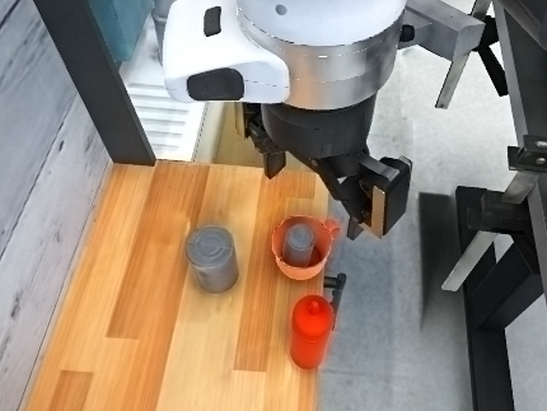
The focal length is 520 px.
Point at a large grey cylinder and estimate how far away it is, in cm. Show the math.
Location: (215, 248)
Edge pixels: (189, 263), (236, 255)
Span in the image = √((236 - 189)² + (263 - 255)²) = 48 px
Actual span ≈ 4.2 cm
Distance from the camera = focal length × actual span / span in the image = 520 × 4.2 / 48 = 45.5 cm
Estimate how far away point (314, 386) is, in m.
0.460
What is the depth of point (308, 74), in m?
0.256
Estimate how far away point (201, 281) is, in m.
0.485
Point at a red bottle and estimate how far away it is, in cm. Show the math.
Location: (313, 330)
Edge pixels: (291, 331), (330, 333)
Span in the image = √((330 - 291)² + (333 - 331)²) = 39 px
Actual span ≈ 3.1 cm
Distance from the camera = focal length × actual span / span in the image = 520 × 3.1 / 39 = 41.3 cm
